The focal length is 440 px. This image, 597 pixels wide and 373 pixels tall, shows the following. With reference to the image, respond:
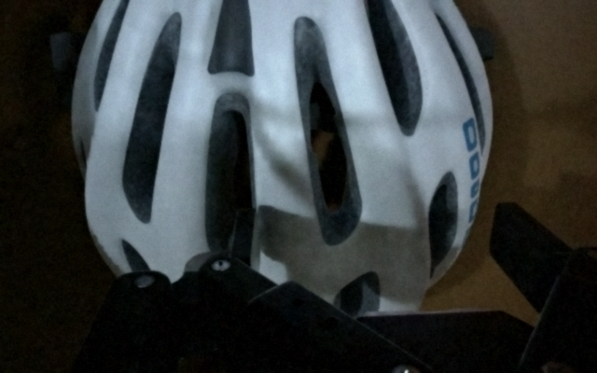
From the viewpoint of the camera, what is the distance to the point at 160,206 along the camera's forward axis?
0.555 ft

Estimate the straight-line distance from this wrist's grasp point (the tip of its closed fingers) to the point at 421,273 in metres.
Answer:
0.03

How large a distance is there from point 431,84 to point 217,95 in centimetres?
7.8

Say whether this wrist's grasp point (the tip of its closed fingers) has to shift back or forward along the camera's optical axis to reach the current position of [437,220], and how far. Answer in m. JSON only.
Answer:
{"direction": "forward", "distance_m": 0.027}

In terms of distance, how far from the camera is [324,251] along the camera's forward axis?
0.17 m

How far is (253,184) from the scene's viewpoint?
16.2 centimetres

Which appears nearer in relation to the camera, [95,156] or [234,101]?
[234,101]

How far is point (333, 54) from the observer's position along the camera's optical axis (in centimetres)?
14.8

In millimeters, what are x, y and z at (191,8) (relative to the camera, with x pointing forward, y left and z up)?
(151, 37, 61)

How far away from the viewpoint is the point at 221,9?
0.491ft

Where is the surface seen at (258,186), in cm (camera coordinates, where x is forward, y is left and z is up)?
(15.9, 1.4, 0.0)

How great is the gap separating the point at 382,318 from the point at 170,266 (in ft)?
0.36

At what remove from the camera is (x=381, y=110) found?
0.15 meters

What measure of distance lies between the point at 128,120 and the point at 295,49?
0.229 feet

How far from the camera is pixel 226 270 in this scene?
0.11 m

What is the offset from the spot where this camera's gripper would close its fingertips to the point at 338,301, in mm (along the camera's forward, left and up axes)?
(13, 11, -37)

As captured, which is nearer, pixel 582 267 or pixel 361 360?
pixel 361 360

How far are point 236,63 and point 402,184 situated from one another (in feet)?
0.24

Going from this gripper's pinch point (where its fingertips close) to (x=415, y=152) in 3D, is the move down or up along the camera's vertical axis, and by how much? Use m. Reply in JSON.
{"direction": "up", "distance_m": 0.024}

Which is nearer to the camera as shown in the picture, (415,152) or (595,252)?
(595,252)

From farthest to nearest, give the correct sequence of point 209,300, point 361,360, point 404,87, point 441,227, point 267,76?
point 441,227 → point 404,87 → point 267,76 → point 209,300 → point 361,360

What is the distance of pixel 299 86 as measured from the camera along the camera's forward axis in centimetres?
15.3

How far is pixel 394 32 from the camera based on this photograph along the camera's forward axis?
16.2 centimetres

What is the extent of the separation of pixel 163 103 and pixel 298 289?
115mm

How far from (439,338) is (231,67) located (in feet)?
0.36

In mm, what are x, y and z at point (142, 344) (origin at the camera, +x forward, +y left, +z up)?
(87, 31, -31)

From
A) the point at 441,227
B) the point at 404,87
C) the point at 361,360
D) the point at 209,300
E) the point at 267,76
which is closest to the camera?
the point at 361,360
